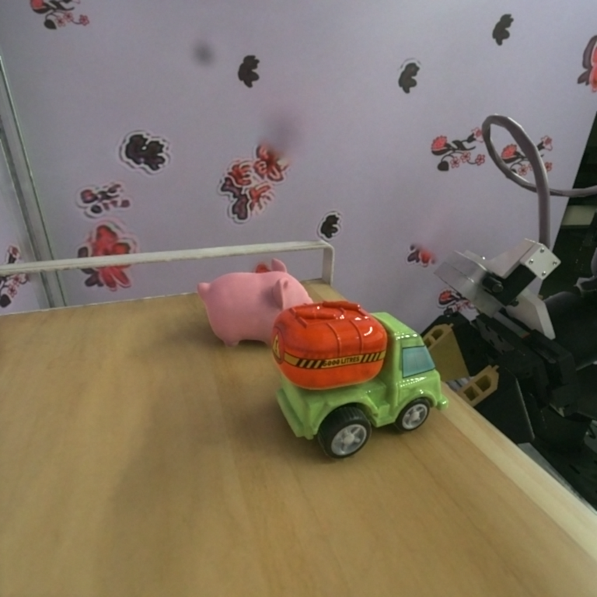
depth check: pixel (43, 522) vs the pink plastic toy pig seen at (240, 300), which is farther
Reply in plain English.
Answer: The farther one is the pink plastic toy pig seen at (240, 300).
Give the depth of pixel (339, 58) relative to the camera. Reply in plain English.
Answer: 563 millimetres or so.
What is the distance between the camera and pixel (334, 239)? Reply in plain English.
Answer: Estimated at 684 millimetres.
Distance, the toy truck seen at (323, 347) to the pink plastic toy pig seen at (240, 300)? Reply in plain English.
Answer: Just about 60 millimetres.
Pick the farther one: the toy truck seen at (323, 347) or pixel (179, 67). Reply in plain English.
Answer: The farther one is pixel (179, 67).
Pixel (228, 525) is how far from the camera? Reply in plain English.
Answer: About 79 millimetres.
